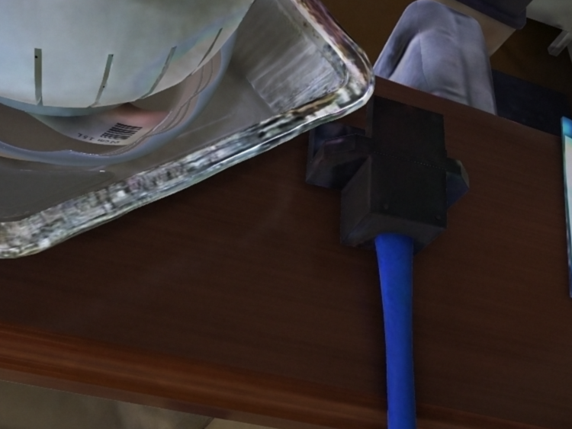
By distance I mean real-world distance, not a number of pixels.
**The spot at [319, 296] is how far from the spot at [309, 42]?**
About 16 centimetres.

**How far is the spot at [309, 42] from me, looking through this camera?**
About 39 centimetres.

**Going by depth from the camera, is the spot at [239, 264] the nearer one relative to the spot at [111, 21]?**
Nope.

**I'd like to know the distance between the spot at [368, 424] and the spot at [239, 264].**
About 11 centimetres.

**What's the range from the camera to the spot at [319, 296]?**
About 35 centimetres.

